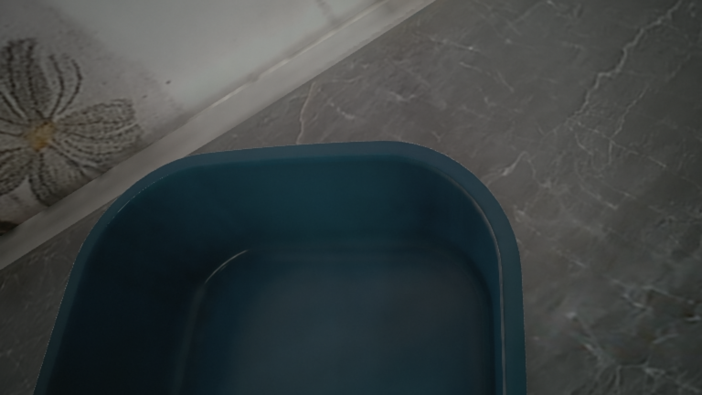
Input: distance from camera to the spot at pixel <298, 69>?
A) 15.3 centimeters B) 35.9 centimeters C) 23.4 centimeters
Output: B
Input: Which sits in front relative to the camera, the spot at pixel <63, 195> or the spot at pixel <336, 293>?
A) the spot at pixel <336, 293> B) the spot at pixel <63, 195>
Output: A
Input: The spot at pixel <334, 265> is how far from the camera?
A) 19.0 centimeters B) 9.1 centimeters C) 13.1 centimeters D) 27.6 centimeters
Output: D
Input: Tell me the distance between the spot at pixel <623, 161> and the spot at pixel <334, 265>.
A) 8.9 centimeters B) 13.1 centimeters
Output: B
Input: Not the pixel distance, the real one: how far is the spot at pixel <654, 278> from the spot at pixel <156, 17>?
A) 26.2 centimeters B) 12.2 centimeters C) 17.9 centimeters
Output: A
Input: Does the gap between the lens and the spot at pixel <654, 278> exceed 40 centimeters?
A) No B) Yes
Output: A
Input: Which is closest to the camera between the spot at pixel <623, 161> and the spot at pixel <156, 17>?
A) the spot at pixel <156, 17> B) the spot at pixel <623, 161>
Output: B
